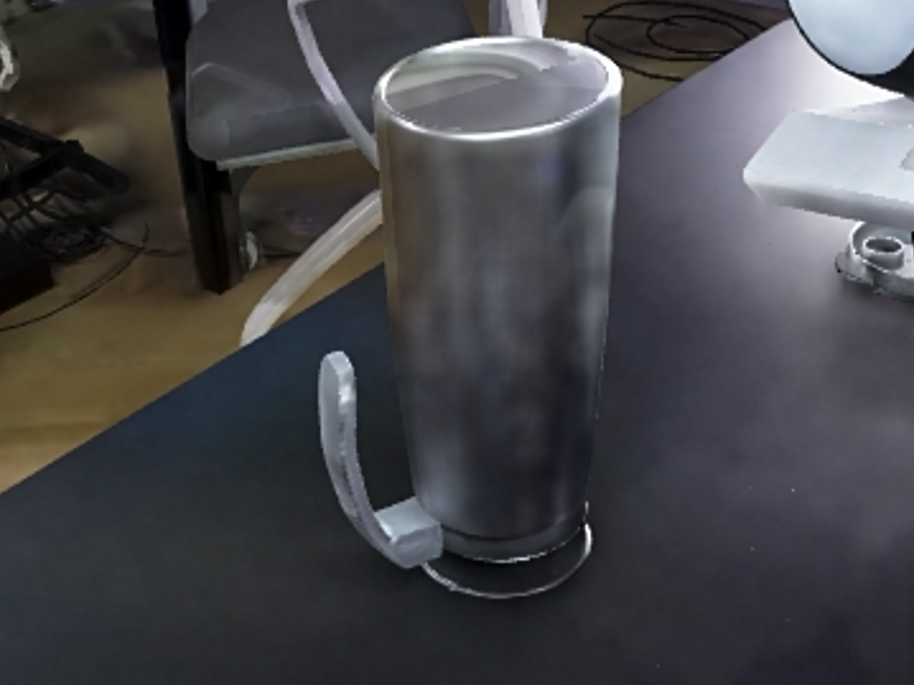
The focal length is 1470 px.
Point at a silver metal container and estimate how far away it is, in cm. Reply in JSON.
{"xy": [482, 115], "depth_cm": 54.3}
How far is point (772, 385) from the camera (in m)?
0.780
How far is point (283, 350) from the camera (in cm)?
86.3
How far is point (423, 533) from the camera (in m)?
0.663
